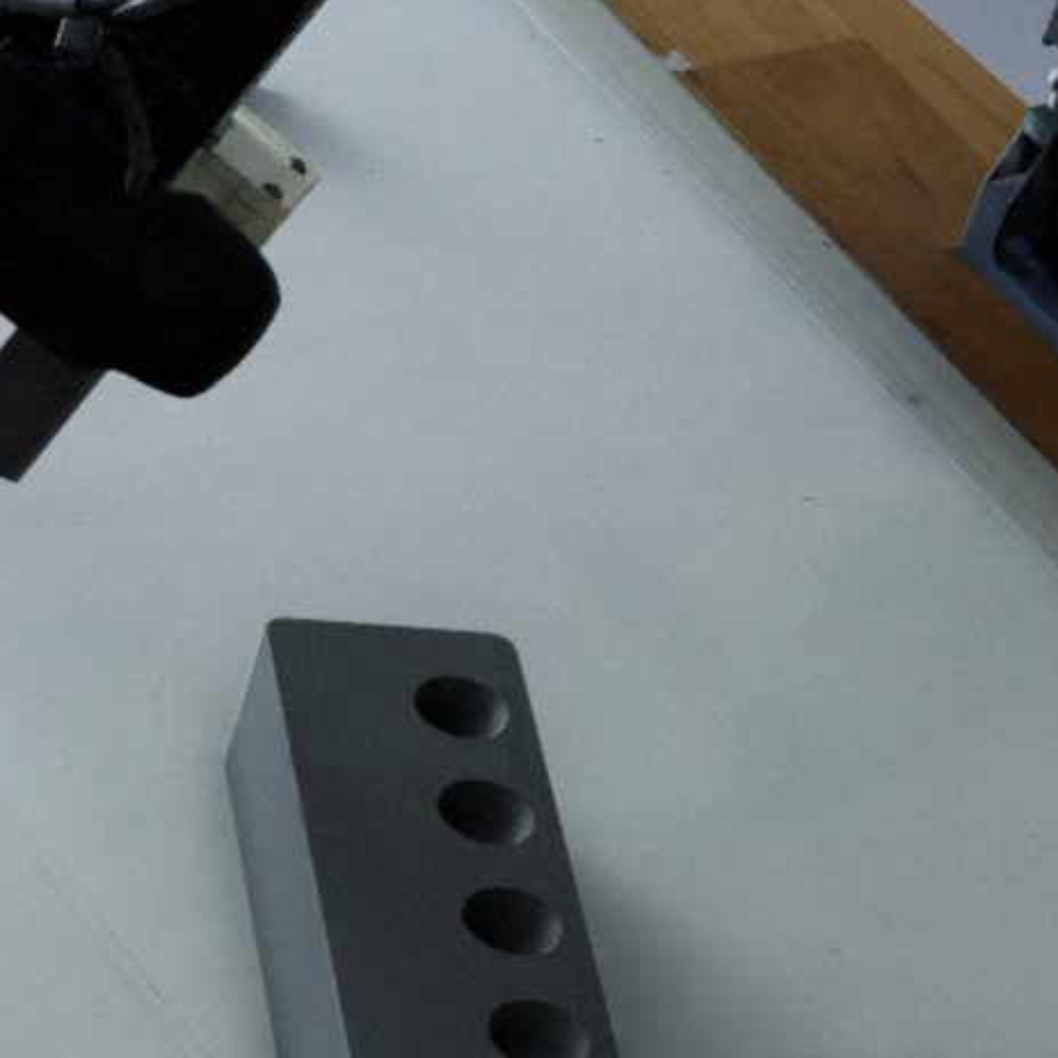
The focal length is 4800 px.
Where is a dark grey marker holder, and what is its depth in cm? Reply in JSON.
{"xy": [444, 956], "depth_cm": 81.4}
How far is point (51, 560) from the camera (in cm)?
92.6
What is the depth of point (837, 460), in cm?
99.3
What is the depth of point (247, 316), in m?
0.78
